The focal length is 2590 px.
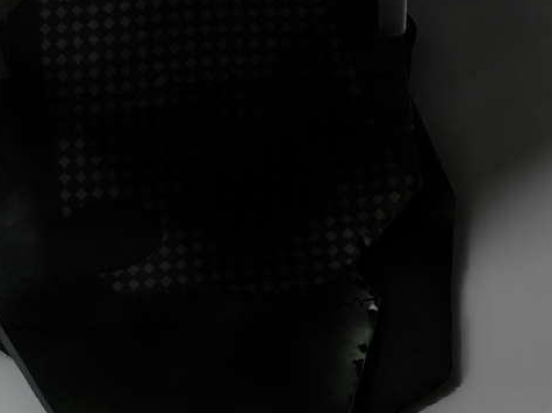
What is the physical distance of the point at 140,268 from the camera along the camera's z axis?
0.683 metres

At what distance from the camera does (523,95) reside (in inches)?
28.51

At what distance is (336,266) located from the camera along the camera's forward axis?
67.5 centimetres

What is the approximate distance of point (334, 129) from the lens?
68.8 cm

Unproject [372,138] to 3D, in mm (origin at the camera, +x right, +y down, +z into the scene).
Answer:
(26, -18, 687)

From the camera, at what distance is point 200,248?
684 millimetres

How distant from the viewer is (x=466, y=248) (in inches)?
27.89

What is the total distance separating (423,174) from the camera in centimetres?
69.3

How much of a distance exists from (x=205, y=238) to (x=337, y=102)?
51 mm

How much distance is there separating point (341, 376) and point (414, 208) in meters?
0.057

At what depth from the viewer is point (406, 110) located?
0.689 m

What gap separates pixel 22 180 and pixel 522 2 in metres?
0.153

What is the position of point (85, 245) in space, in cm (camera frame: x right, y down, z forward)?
(-5.1, 1.0, 68.5)

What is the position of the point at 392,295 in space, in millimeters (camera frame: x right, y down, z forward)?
(30, 23, 675)

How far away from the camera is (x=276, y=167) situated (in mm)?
687
